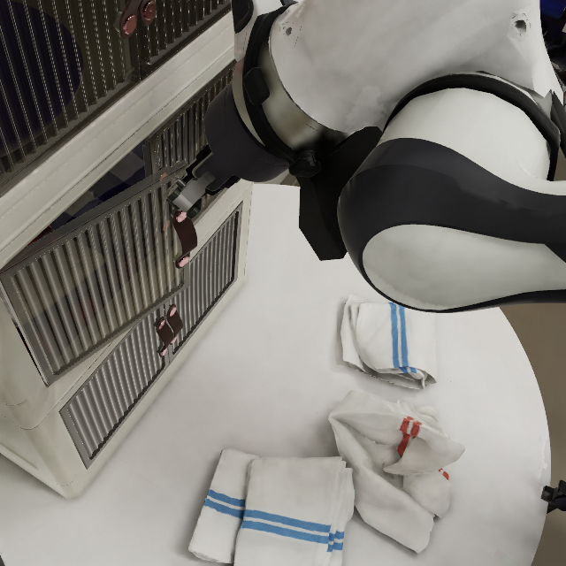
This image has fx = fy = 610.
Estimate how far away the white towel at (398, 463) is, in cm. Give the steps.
Physical size ≈ 20.0 cm
Edge pixels: (330, 424), (450, 493)
Apparent size = √((450 - 330)² + (493 - 424)²) = 138 px
Depth = focal length · physical size / apparent size = 610 · 20.0 / 138 = 88.4 cm
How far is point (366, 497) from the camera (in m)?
0.895
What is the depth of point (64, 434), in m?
0.735
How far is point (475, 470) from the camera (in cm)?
96.5
